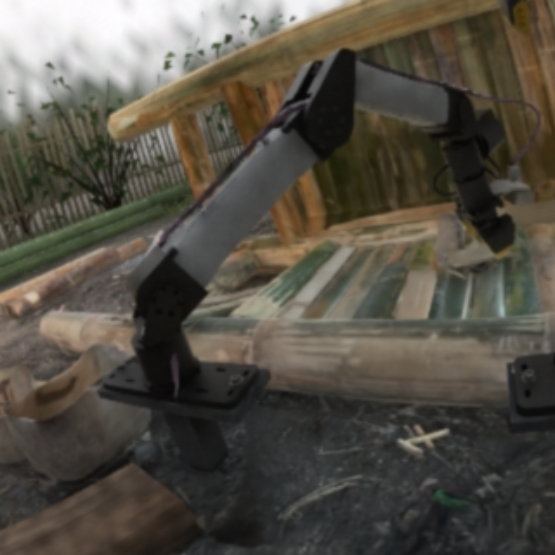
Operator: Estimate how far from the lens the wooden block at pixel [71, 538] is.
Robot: 34.1 cm from the camera.
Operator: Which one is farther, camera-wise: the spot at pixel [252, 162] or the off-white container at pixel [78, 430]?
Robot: The off-white container at pixel [78, 430], I'd say.
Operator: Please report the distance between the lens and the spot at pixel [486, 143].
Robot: I'd estimate 59.9 cm.
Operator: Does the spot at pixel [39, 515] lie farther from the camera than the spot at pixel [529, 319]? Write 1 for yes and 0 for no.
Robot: 0
